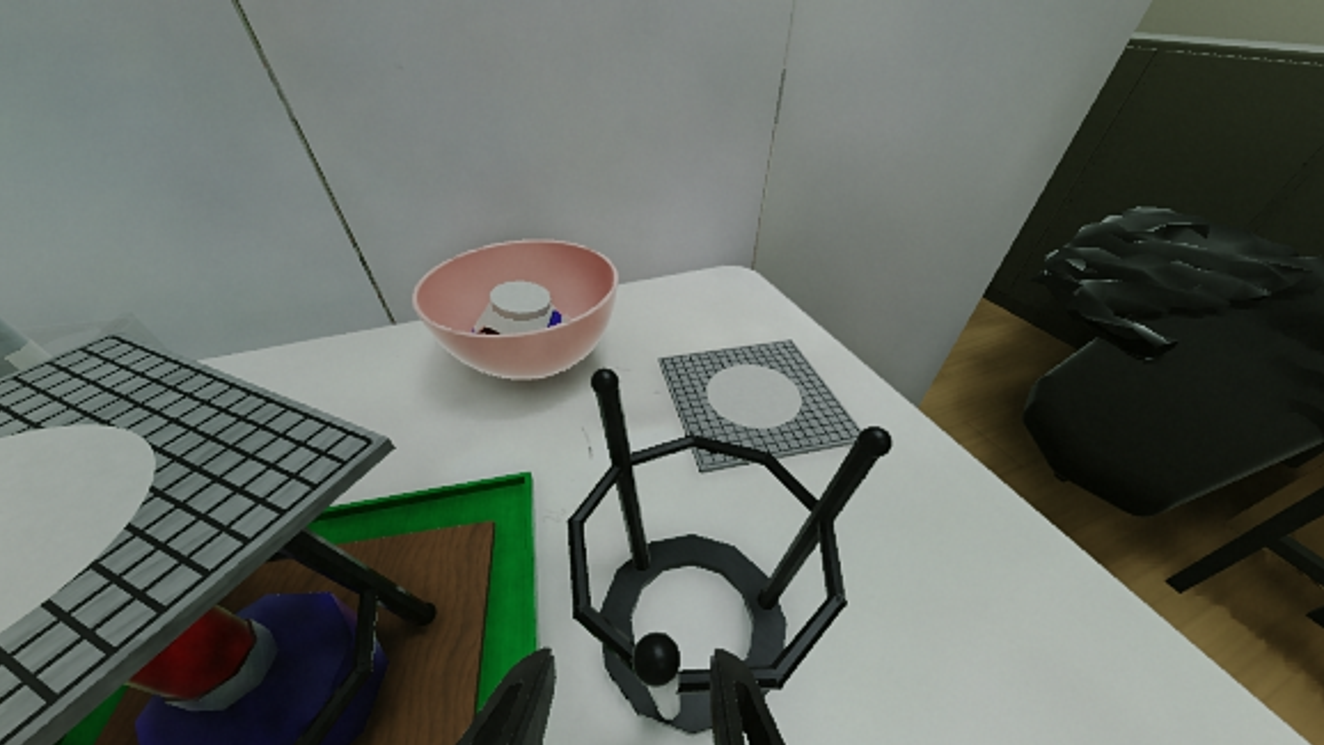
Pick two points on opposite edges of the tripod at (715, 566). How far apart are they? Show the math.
Actual size ≈ 10.0 cm
Edge pixels: (568, 534), (845, 594)
Size in the image = √((845 - 568)² + (594 - 534)²) = 283 px
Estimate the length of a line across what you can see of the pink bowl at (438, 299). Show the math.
Actual size ≈ 14.0 cm
Edge pixels: (415, 309), (613, 309)
Size in the image = 613 - 415 = 198 px
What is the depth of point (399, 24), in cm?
29.3
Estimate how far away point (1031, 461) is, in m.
1.24
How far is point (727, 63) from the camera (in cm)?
38.5
